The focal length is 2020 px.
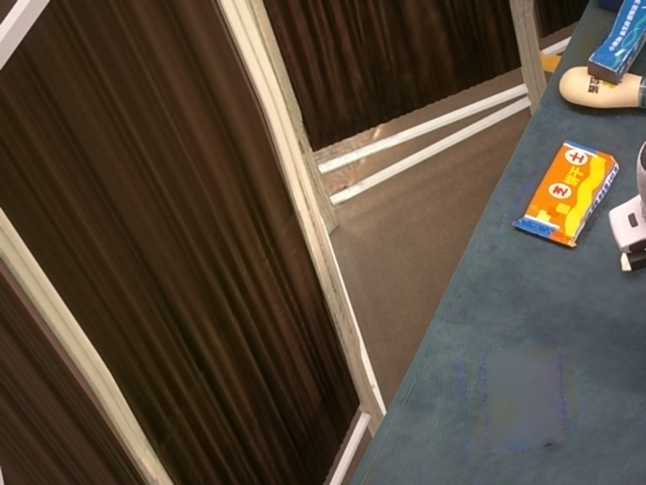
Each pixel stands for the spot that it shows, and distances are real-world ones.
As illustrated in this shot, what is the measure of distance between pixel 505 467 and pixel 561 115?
23.98 inches

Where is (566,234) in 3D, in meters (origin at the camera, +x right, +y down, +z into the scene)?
(0.370, -0.012, 3.073)

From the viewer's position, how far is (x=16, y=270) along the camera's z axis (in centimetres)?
236.7

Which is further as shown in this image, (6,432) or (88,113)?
(88,113)

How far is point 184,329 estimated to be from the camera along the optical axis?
2.802 metres

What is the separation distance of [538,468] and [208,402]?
0.489m

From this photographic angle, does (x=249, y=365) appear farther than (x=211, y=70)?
Yes

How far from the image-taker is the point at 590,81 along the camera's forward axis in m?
3.169

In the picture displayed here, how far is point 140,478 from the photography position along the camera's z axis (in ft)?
9.126

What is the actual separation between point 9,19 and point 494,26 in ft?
5.714

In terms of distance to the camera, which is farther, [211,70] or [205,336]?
[205,336]

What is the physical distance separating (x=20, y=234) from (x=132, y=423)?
0.472m

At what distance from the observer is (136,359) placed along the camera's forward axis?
2.710 meters

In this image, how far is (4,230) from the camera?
2.317 m

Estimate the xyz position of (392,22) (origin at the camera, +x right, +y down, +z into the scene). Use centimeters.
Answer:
(12.5, -39.7, 364.9)

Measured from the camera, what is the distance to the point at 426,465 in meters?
2.950

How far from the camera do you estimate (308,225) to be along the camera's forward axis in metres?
3.052
